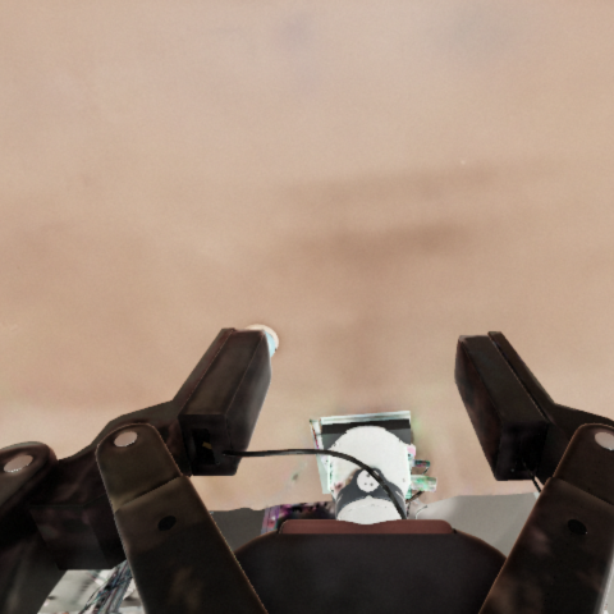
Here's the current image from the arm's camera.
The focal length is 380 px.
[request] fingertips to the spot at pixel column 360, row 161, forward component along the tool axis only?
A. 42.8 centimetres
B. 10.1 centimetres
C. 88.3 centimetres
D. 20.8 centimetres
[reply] A
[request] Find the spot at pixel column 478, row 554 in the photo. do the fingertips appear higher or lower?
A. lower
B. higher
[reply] B
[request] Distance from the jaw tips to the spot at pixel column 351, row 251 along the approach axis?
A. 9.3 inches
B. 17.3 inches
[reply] B
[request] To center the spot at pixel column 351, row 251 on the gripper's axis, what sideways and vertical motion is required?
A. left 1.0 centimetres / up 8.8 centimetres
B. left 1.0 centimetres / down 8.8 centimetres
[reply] B
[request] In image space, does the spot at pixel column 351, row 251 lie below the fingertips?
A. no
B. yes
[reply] A
